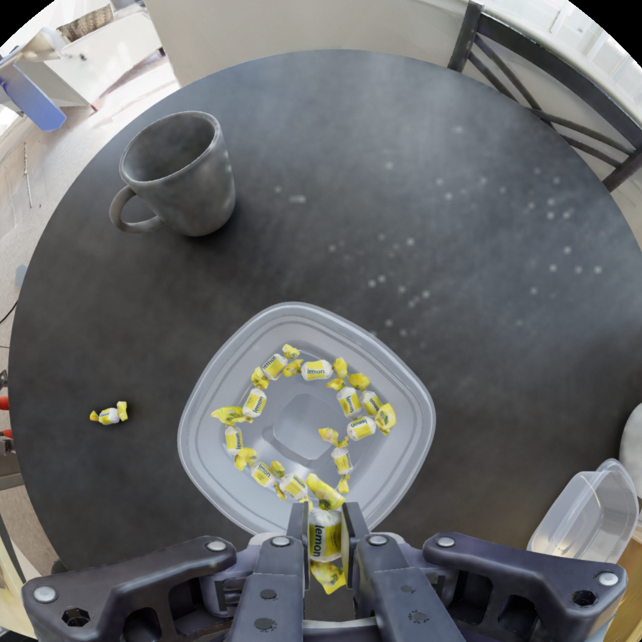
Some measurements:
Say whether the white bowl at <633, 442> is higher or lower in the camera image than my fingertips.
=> higher
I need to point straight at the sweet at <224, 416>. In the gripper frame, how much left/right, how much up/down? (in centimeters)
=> left: 7.8 cm, up: 3.6 cm
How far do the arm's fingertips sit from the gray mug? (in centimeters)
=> 23.8 cm
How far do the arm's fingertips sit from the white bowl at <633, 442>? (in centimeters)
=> 40.7 cm
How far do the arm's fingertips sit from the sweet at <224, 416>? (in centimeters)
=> 14.9 cm
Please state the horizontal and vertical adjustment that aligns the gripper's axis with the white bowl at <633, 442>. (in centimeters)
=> right: 39.5 cm, down: 2.6 cm
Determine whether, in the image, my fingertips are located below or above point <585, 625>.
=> above
